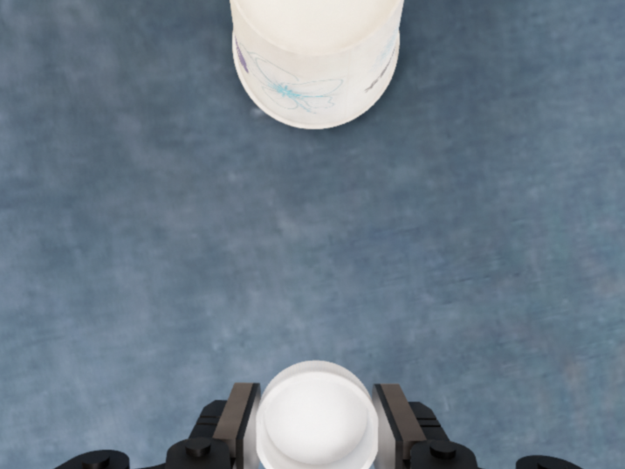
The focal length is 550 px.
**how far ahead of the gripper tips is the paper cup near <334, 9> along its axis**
Approximately 3 cm.

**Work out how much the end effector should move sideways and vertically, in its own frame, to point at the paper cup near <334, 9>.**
Right: 1 cm, up: 12 cm.

